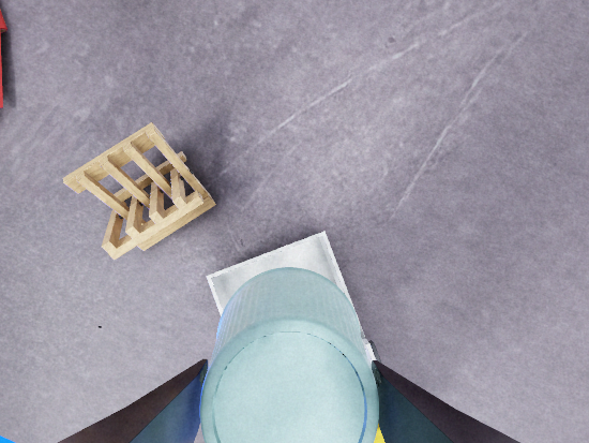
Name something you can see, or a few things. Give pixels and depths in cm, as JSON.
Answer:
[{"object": "blue cup", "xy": [293, 351], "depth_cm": 10.9}, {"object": "rack", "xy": [160, 185], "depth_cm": 29.3}]

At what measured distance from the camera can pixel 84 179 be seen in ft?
0.85

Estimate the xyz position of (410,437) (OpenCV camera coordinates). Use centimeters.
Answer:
(3.1, 5.8, 9.5)

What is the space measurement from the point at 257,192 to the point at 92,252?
16.3cm

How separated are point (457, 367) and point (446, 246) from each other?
0.369ft

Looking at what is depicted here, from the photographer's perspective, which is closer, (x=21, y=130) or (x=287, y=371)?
(x=287, y=371)

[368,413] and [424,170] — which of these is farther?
[424,170]

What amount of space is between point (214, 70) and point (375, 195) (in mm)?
194

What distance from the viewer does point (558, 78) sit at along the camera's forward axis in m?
0.35

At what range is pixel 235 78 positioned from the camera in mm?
344

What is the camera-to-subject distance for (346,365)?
0.11 meters

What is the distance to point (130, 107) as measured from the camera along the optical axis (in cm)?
34.1

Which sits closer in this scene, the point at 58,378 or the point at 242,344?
the point at 242,344

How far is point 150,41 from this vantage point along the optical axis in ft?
1.14

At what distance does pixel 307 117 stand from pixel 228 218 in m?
0.12

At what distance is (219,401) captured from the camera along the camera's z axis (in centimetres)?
10.7

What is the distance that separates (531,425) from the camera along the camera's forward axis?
32.6cm

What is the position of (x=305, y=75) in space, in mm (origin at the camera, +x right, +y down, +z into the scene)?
(11, -139, 346)
